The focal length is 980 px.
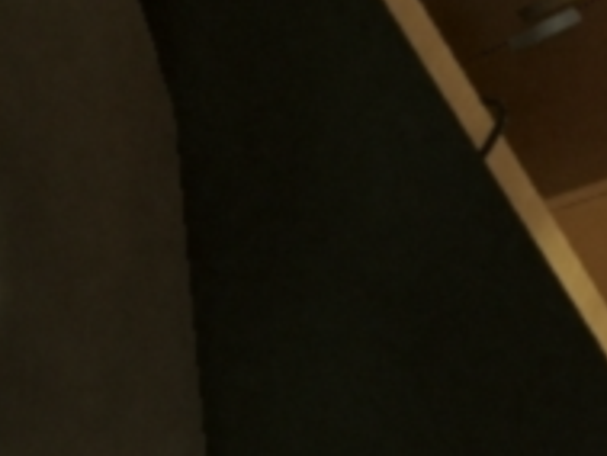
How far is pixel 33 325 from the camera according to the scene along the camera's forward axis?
0.113m

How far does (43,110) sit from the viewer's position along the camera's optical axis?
0.430 feet

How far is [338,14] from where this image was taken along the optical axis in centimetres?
46.8

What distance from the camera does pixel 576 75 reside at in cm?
156.4

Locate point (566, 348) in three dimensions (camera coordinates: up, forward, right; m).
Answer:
(-0.066, 0.538, 0.145)

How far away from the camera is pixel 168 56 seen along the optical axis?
38.0cm

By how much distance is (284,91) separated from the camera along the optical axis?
1.390 ft

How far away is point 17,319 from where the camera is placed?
0.106 metres

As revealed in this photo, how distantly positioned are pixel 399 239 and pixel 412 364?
59 millimetres

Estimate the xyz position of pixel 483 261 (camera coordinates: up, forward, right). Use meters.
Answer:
(-0.017, 0.501, 0.092)

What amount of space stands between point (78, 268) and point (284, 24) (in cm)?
31.0

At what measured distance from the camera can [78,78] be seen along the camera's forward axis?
160mm

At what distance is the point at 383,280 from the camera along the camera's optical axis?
0.438 m

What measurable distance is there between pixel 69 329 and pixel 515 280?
0.413 m

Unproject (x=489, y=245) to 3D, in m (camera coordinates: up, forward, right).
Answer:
(-0.009, 0.509, 0.097)
